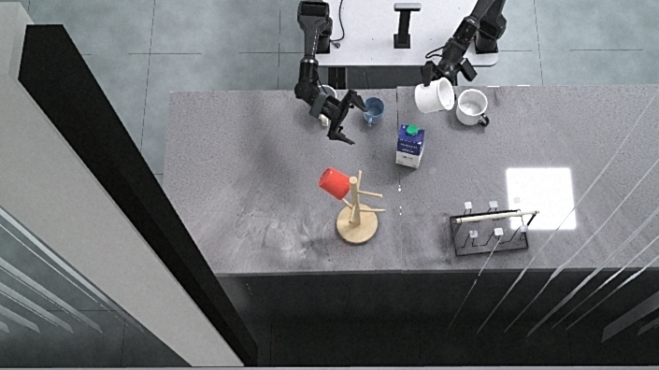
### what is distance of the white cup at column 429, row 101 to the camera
Close to 2.5 m.

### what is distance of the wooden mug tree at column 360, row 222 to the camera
Close to 2.6 m.

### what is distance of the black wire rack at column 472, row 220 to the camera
Close to 2.5 m.

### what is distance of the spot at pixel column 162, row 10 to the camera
Close to 3.9 m.

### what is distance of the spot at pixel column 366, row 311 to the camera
Close to 3.2 m.

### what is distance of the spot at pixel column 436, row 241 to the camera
Close to 2.6 m.

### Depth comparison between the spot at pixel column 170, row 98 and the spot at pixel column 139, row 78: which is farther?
My answer is the spot at pixel column 139, row 78.

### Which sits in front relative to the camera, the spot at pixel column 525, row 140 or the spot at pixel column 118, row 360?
Closer: the spot at pixel column 525, row 140

